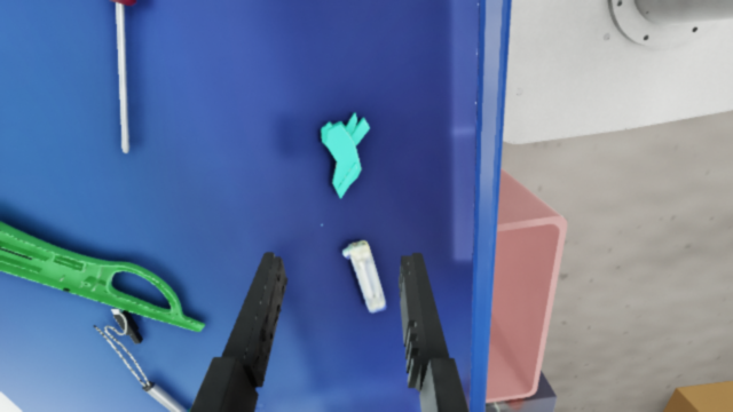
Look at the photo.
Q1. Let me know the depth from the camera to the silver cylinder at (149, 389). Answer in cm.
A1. Maybe 26.4cm.

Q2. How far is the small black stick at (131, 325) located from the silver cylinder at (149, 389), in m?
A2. Close to 0.071m.

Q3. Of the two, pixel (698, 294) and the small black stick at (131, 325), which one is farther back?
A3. pixel (698, 294)

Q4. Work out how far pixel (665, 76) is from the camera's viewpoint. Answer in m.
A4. It's roughly 0.610m from the lens.

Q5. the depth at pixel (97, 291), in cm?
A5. 22.2cm, roughly.

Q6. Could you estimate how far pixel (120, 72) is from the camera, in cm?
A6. Roughly 15.5cm from the viewpoint.

